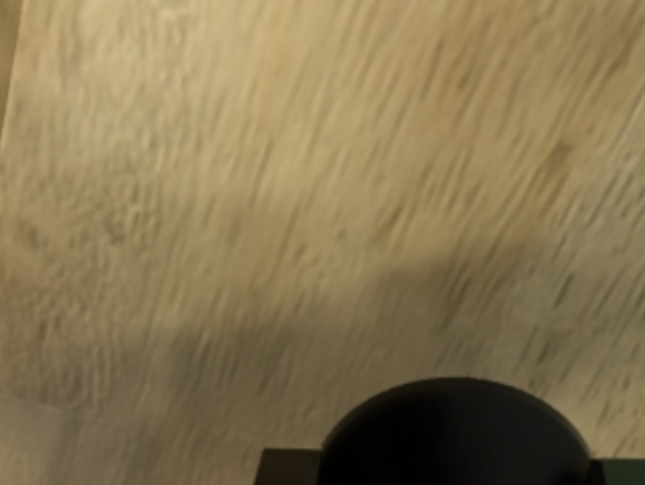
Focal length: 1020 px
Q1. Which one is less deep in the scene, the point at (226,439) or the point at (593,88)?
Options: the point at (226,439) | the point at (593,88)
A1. the point at (593,88)

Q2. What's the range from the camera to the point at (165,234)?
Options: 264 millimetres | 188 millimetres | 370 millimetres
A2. 188 millimetres

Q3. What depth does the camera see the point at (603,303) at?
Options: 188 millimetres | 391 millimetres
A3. 188 millimetres

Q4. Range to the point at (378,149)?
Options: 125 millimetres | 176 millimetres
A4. 176 millimetres

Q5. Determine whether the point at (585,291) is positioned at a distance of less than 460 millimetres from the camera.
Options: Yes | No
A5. Yes

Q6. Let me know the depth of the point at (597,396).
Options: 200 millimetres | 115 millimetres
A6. 200 millimetres

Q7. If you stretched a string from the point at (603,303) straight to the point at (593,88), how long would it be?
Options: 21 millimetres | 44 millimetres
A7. 44 millimetres

